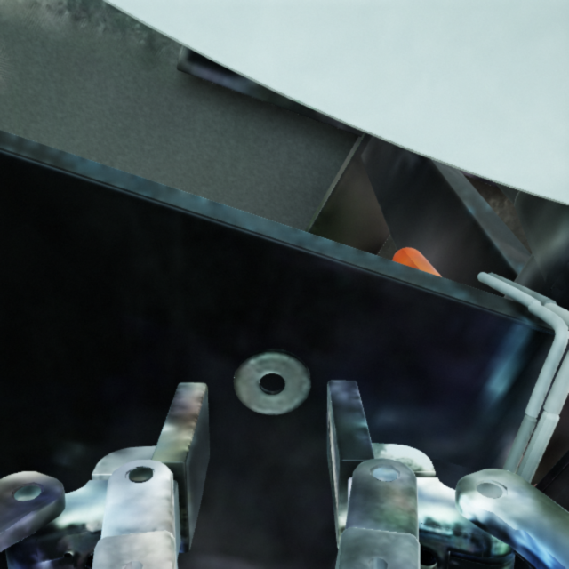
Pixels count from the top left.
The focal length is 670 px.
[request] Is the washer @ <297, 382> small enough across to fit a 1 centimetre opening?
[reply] No.
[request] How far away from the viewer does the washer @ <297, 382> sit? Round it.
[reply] It's roughly 18 centimetres from the lens.
